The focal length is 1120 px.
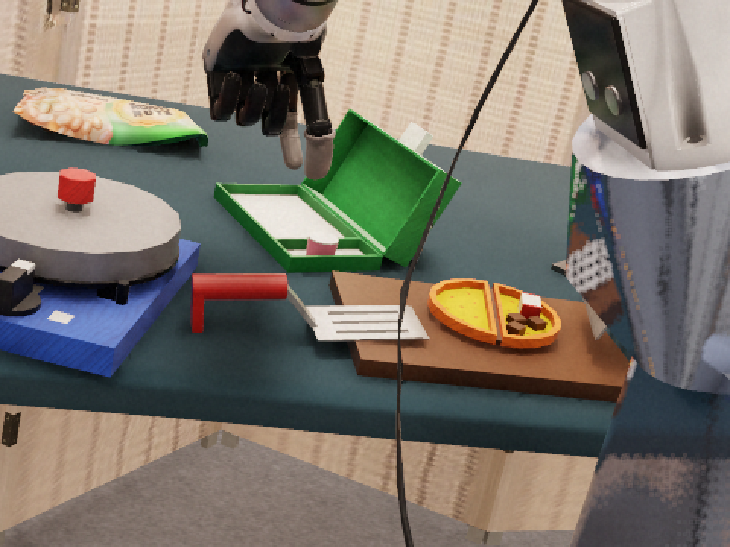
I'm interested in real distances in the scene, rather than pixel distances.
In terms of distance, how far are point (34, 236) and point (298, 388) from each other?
0.212 meters

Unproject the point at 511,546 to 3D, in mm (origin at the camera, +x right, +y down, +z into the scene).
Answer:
(256, 477, 1954)

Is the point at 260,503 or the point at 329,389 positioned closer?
the point at 329,389

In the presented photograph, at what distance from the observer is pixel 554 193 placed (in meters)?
1.347

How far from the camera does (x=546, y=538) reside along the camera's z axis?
78.64 inches

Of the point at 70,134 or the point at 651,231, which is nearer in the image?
the point at 651,231

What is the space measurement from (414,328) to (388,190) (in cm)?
25.2

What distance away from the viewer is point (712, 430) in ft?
1.658

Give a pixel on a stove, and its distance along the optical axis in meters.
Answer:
(43,315), 0.749 meters

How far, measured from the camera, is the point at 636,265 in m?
0.502

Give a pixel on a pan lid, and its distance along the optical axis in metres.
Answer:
[69, 245], 0.773 metres

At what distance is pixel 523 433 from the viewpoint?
0.809 meters

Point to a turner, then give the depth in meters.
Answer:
(224, 289), 0.810 meters

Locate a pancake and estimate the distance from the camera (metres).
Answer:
(453, 300), 0.924 metres

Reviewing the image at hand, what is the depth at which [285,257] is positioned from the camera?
960 mm

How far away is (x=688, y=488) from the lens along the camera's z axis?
1.704 ft

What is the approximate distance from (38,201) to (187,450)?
1.246 m

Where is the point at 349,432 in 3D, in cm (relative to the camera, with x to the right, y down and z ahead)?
(-1.1, 11.2, 78.5)

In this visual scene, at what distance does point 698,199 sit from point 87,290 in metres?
0.467

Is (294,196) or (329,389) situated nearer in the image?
(329,389)

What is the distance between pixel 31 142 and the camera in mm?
1132
